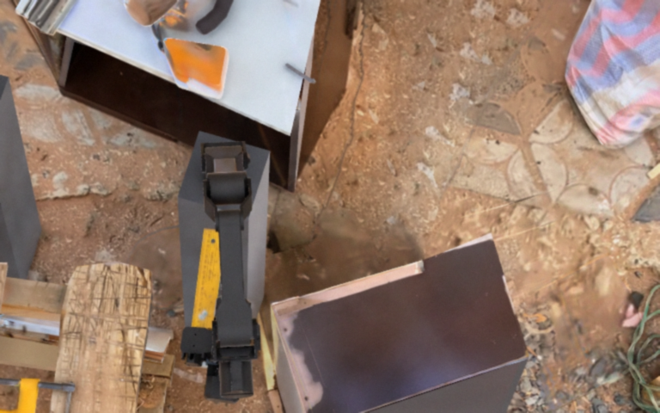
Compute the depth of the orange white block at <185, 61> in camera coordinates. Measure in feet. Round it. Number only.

16

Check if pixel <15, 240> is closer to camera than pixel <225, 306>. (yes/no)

No

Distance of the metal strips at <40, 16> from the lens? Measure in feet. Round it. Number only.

17

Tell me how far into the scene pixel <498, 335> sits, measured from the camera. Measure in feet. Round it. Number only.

16

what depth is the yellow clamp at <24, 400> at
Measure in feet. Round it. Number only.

15

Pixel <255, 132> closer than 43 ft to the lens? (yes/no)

Yes

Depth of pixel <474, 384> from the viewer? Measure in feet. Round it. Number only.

16

